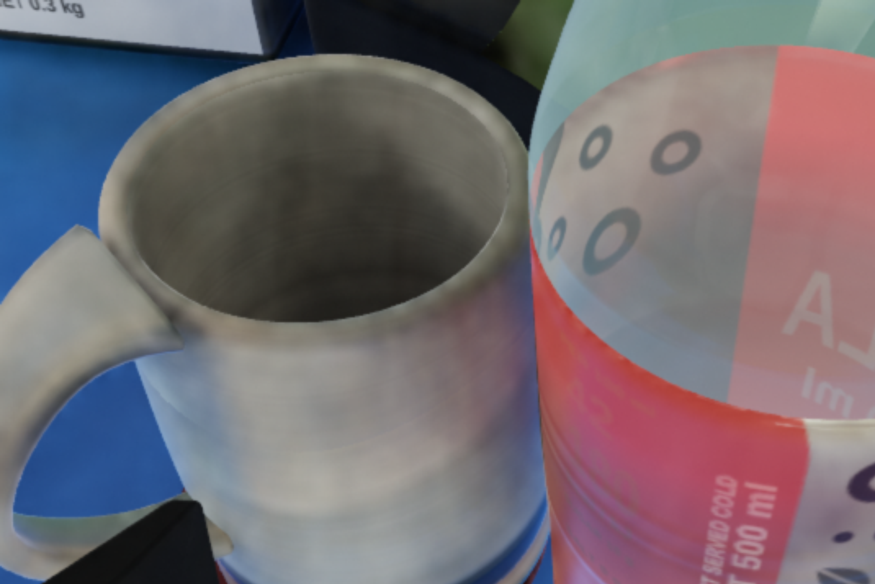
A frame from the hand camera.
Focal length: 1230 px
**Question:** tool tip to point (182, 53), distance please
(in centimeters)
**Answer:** Something like 33.5 cm.

